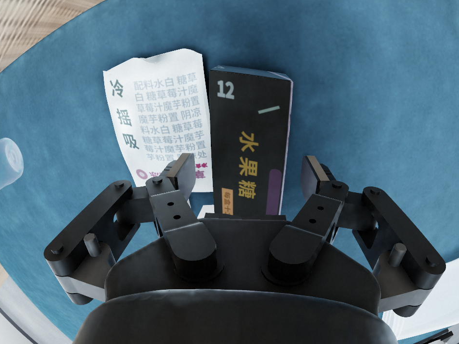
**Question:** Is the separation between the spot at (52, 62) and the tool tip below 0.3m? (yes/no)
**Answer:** Yes.

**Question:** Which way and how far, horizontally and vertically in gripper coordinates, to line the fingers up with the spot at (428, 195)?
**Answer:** 0.193m right and 0.050m down.

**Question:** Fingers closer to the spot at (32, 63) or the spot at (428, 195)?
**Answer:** spot at (428, 195)

